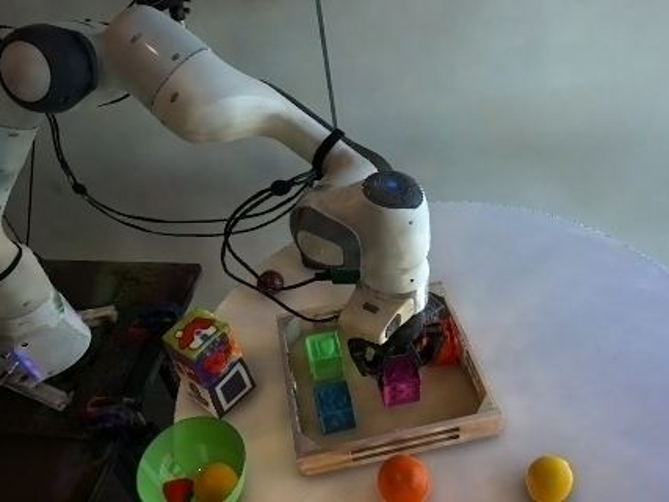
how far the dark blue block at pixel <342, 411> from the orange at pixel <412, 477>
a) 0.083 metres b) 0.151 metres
b) 0.151 metres
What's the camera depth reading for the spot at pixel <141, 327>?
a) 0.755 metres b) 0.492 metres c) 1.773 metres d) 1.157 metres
d) 1.157 metres
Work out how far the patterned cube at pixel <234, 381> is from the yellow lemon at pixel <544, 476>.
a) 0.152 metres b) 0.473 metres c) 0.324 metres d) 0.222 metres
b) 0.473 metres
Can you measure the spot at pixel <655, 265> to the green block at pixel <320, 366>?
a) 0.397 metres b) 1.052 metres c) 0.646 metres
c) 0.646 metres
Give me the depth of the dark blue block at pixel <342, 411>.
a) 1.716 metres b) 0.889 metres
b) 0.889 metres
